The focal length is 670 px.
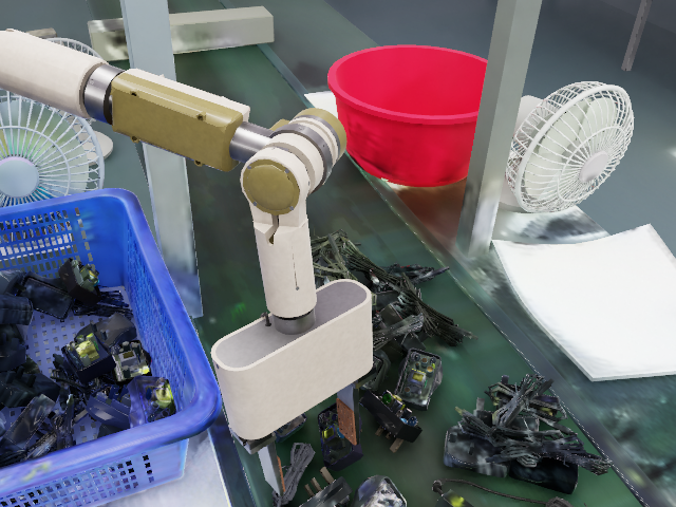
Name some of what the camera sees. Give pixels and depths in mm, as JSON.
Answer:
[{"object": "blue plastic basket", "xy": [111, 242], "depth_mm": 978}]

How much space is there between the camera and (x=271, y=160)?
0.483 meters

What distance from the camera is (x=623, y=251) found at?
112.6 cm

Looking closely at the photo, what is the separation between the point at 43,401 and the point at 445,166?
78.1 cm

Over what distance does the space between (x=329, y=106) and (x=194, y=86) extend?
1.139 feet

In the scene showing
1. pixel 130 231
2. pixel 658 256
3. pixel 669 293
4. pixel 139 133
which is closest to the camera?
pixel 139 133

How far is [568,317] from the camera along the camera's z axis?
3.250 ft

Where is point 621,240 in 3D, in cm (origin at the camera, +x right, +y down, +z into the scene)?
(48.1, -2.2, 115.3)

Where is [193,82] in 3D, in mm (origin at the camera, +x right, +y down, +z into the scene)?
(-354, -419, 1644)

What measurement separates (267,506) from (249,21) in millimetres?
1412

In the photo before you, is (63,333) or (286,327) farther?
(63,333)

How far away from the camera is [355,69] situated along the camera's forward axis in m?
1.372

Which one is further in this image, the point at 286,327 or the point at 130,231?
the point at 130,231

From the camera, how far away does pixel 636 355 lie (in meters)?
0.933

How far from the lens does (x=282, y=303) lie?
53.9 cm

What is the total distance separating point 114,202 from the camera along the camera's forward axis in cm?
94.8

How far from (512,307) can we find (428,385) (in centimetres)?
23.4

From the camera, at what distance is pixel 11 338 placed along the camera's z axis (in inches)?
33.22
